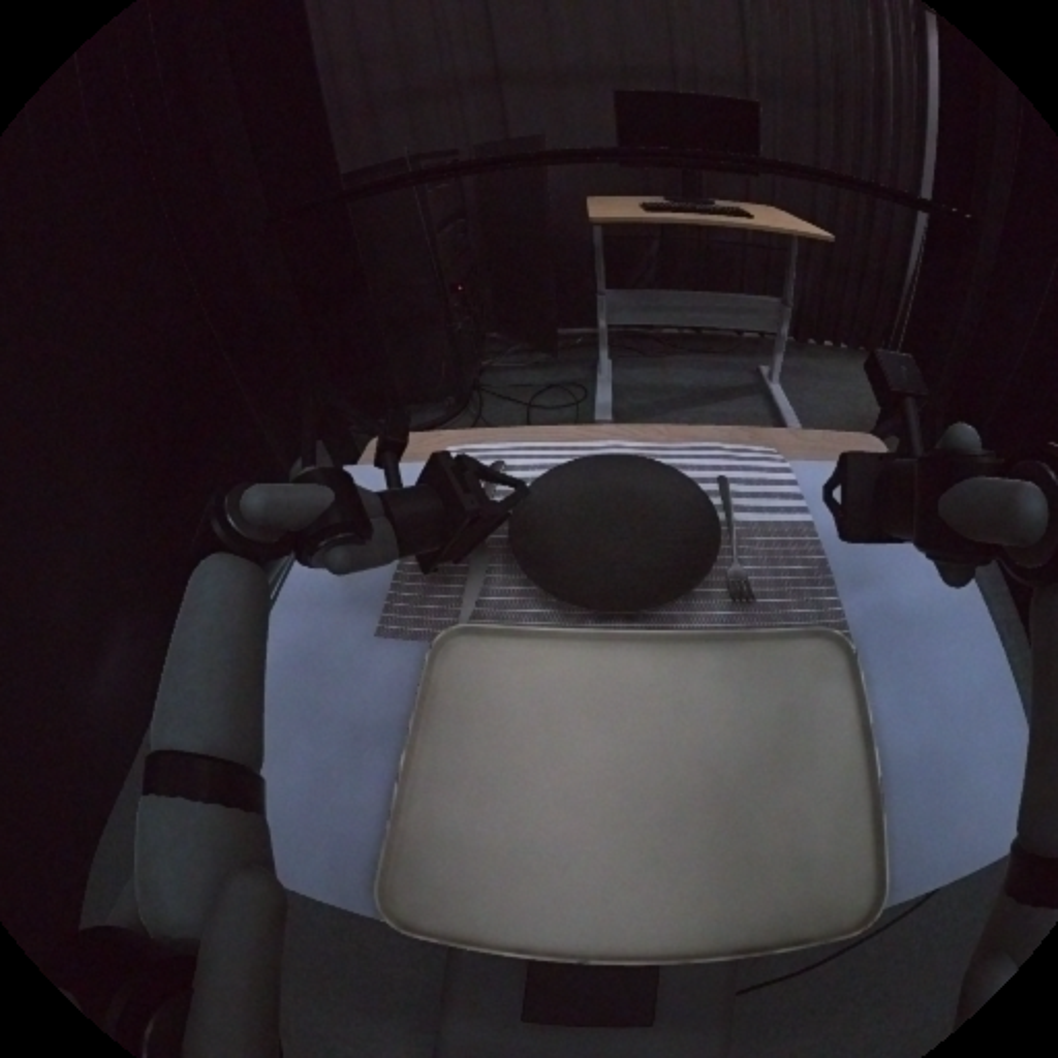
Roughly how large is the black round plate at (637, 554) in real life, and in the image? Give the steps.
Physical span ~ 20.8 cm
Edge pixels: (508, 535), (721, 535)
Span in pixels = 721 - 508 = 213 px
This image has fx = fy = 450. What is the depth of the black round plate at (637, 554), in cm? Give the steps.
Depth = focal length * physical span / span in pixels = 450 * 20.8 / 213 = 43.9 cm
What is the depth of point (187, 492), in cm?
115.2
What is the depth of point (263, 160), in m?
0.967
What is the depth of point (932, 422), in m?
1.043
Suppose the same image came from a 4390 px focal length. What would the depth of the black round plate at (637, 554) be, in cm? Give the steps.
Depth = focal length * physical span / span in pixels = 4390 * 20.8 / 213 = 428.7 cm
